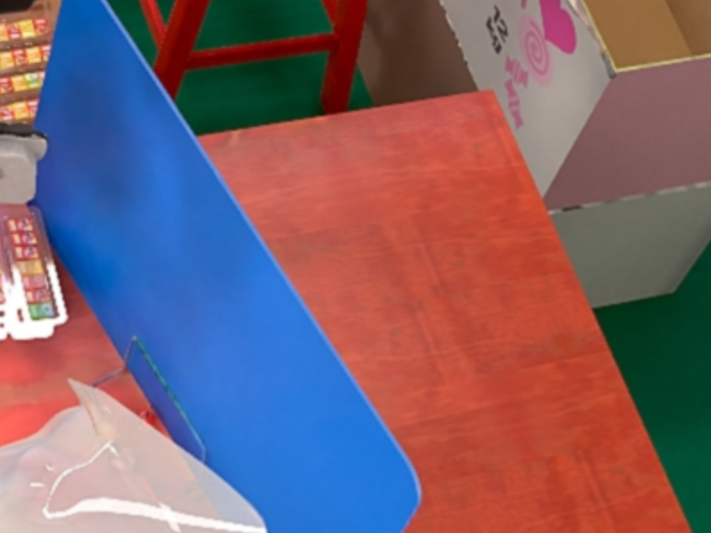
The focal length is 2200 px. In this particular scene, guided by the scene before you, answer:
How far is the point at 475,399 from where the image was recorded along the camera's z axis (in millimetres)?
2314

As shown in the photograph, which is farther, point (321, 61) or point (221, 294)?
point (321, 61)

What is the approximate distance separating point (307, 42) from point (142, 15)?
12.22 inches

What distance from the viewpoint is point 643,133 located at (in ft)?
9.350

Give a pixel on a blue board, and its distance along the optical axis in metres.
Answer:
(325, 442), 1.896 metres

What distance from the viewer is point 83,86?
6.746 ft

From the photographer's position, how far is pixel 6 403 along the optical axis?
217.5cm

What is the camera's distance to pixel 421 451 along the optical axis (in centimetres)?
226.4

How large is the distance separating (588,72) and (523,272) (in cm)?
42.1

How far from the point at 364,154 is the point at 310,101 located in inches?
35.70

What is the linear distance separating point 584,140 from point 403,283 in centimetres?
53.1

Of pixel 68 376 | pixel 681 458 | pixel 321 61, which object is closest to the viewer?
pixel 68 376

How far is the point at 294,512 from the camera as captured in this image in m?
2.002

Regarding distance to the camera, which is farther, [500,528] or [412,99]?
[412,99]

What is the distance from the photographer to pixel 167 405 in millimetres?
2168

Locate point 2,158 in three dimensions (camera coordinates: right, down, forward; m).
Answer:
(-0.289, -0.089, 1.801)

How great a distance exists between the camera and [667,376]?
3.237m

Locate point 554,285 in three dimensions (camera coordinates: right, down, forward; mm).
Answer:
(219, 21, 2419)
